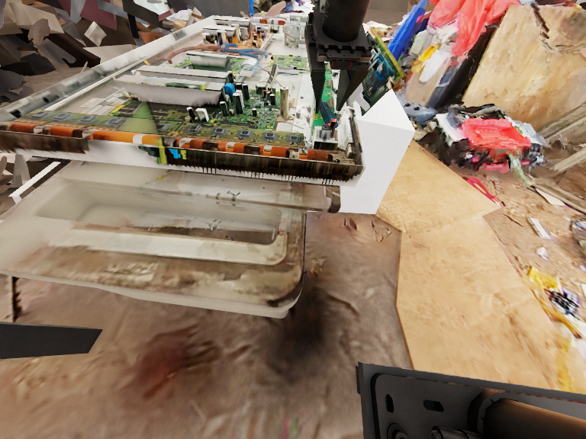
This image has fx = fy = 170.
Measured from the camera, the farther of the spot at pixel (484, 344) and the spot at pixel (325, 10) is the spot at pixel (484, 344).
Going straight from the spot at pixel (410, 309) to the spot at pixel (175, 257) covers 0.513 m.
From where the picture was taken, the spot at pixel (175, 257) is about 0.208 m away.
